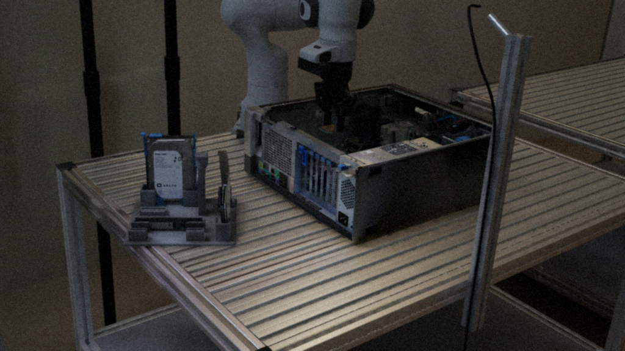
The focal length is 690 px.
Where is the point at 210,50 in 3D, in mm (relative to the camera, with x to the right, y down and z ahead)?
(-369, -453, 2479)

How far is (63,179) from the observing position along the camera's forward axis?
166.4cm

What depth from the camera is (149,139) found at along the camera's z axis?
1430mm

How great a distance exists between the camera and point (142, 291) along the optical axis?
7.764 ft

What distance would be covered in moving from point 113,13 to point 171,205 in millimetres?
991

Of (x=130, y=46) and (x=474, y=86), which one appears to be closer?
(x=130, y=46)

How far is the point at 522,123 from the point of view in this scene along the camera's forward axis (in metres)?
2.248

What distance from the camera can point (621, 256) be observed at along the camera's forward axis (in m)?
2.440

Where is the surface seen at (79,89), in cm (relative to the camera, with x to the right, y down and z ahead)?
(-76.1, -27.9, 223.7)

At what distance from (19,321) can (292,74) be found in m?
1.340

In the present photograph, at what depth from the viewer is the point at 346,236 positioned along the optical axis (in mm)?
1393

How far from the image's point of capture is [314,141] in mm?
1430

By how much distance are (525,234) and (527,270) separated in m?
0.984

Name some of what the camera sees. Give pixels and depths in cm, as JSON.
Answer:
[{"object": "grey parts holder", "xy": [137, 230], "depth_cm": 133.4}, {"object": "expansion card", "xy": [223, 206], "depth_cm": 133.9}, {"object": "hard drive", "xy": [163, 170], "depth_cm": 145.8}]

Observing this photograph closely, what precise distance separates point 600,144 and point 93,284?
172.7 cm

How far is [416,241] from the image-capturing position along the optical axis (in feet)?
4.614

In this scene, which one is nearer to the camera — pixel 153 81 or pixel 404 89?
pixel 404 89
